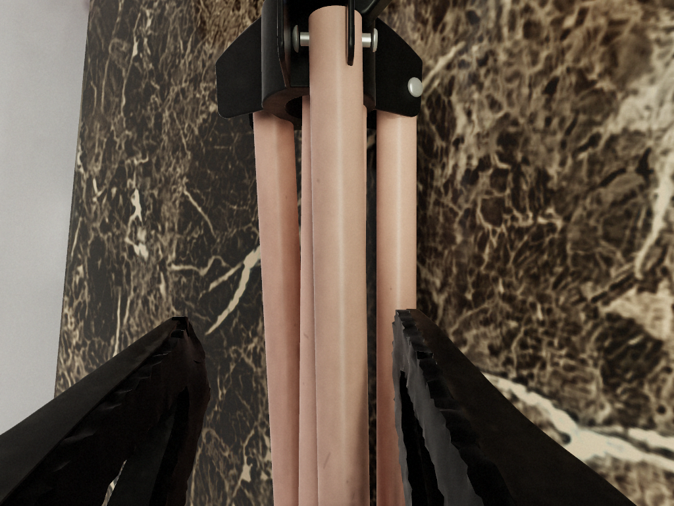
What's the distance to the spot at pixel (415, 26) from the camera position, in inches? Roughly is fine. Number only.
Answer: 6
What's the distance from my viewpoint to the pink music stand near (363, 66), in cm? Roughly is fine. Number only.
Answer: 11
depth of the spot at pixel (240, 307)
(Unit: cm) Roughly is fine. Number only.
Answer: 20
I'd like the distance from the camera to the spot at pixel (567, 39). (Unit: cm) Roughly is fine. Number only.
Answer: 12
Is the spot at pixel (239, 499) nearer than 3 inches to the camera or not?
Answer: no
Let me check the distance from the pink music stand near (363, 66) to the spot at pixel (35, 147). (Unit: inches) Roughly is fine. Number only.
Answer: 12
